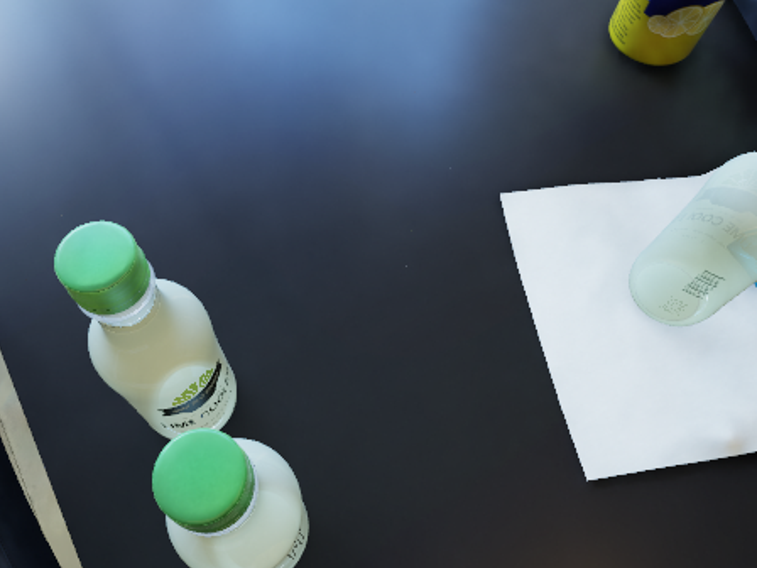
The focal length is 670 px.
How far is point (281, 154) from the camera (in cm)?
41.8
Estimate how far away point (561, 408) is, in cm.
34.4
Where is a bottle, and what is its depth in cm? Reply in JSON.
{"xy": [675, 289], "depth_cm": 33.3}
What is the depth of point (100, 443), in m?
0.339
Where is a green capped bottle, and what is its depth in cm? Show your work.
Location: (149, 369)
Edge pixels: (112, 388), (212, 331)
Apparent size = sqrt((212 - 112)**2 + (388 - 331)**2) = 115 px
Actual size ~ 4.3 cm
Distance = focal length * actual size / apparent size = 670 * 4.3 / 115 = 25.1 cm
